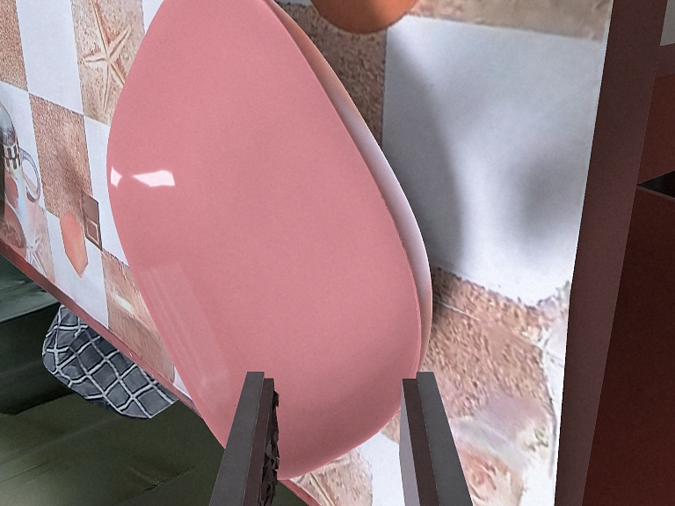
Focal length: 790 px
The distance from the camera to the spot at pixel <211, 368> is 30 cm.
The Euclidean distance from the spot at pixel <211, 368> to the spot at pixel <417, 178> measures 12 cm.
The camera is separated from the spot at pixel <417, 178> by 22 cm.
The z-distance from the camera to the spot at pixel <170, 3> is 24 cm.
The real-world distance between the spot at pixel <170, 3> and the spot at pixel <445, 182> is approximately 10 cm.
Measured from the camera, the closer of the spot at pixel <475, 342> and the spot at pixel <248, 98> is the spot at pixel <475, 342>.
